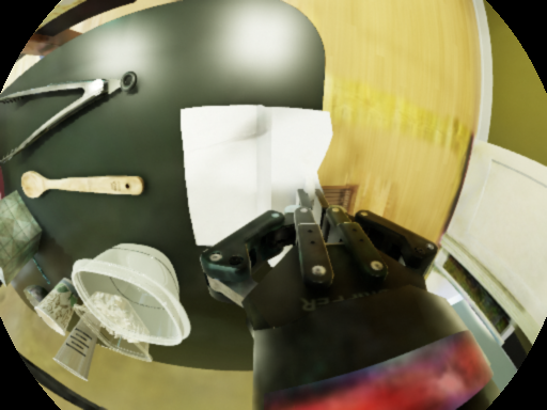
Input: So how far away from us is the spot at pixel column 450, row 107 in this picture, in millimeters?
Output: I'd say 869 millimeters.
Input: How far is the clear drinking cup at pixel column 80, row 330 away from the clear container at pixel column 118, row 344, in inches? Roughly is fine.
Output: Around 4 inches, point to point.
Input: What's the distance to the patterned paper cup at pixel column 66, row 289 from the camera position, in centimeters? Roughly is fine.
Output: Roughly 24 centimeters from the viewpoint.
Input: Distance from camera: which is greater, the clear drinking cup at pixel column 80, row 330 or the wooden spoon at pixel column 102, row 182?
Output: Probably the clear drinking cup.
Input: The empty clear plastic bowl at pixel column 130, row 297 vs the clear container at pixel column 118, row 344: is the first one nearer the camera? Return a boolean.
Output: True
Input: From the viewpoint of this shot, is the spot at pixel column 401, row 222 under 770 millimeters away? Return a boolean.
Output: False
